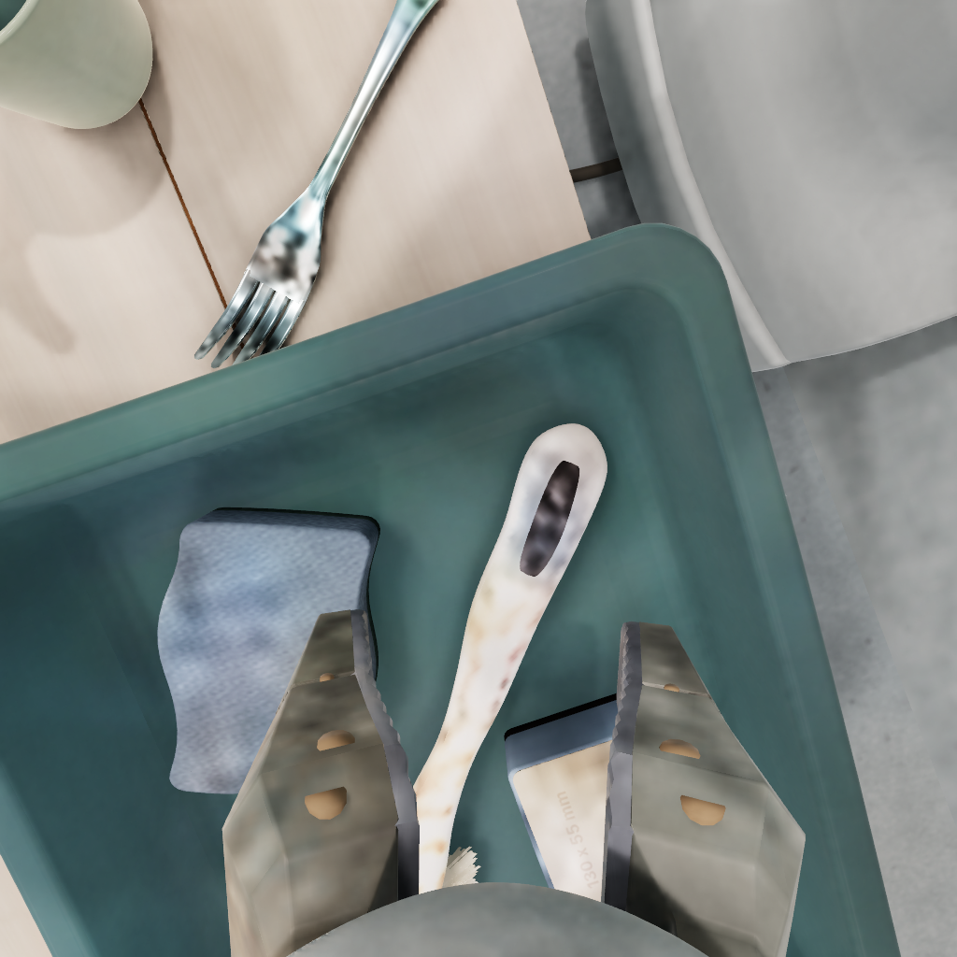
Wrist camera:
Compute the x-y correction (end-effector frame, no approach) needed to point the gripper at the brush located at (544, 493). Use cm. Answer in a sentence. Answer: The planar move that aligns the end effector with the brush is 2.0 centimetres right and 3.0 centimetres up.
Along the gripper's pointing direction, how far is the fingertip plane from the brush? Use cm. Answer in a sentence. Answer: The brush lies ahead of the gripper tips, along the gripper axis, by 6.3 centimetres.
How do I reposition the tool tip sideways and up or down so it's aimed at the silver fork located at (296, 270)? Use cm. Answer in a sentence. Answer: For a straight-on approach to the silver fork, shift the end effector 7.4 centimetres left and 11.2 centimetres up.
How far left or right, up or down, and forward or back must the fingertips move to reach pixel (428, 830)? Use cm. Answer in a sentence. Answer: The hand-frame displacement from the fingertips to pixel (428, 830) is 2.5 centimetres left, 10.3 centimetres down and 3.8 centimetres forward.
how much do we shift the wrist sideways to center the fingers on pixel (921, 289)
Use cm. Answer in a sentence. Answer: The lateral offset of pixel (921, 289) from the gripper fingertips is 28.7 centimetres right.
